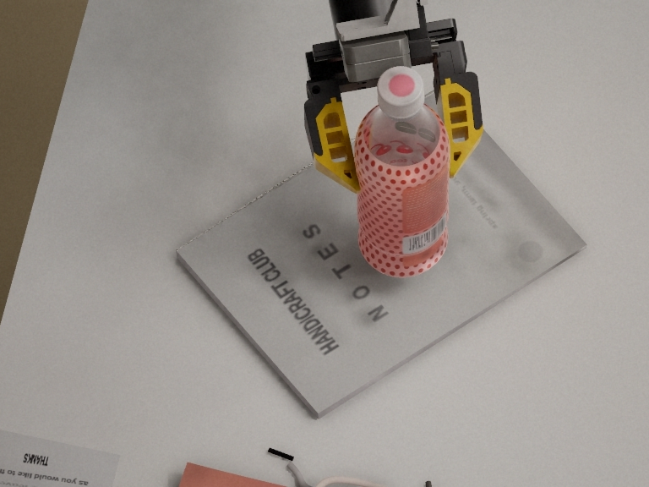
1. What's the distance between point <402, 13> and the pink drink bottle located at <395, 192>? (Unit: metres) Reply in plain English.
~0.12 metres
2. I'd like the distance from the camera to the pink drink bottle located at <395, 192>. (Unit: metres) Reply in plain English.
That's 1.52 metres.
3. How far does point <402, 13> lie from the point of view of this shot? (Unit: metres) Reply in plain English.
Roughly 1.48 metres.
4. depth of point <503, 462>
(Unit: metres) Reply in plain English.
1.61 metres or so.
5. what is distance between point <447, 71> and point <160, 248>
(Unit: metres) Reply in plain English.
Approximately 0.28 metres.
6. How far apart are point <533, 478> and point <429, 292> in real space, point to point? (Unit: metres) Reply in plain English.
approx 0.16 metres
